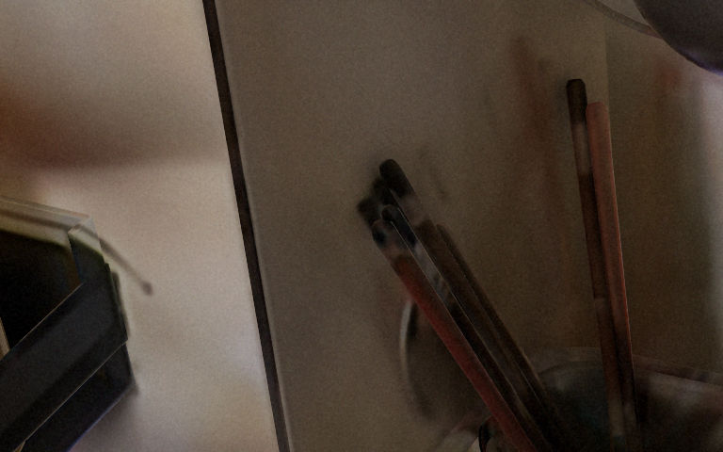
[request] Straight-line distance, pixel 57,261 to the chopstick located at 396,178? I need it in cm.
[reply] 12.2cm or so.
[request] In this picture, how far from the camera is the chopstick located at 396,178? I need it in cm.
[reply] Roughly 80.1cm.
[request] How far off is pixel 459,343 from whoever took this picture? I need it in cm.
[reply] I'd say 79.2cm.
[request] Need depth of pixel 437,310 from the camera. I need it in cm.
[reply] It's about 77.4cm away.
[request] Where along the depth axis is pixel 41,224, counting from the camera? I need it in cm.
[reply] Looks like 79.1cm.
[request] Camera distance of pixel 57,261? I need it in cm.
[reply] Roughly 79.8cm from the viewpoint.
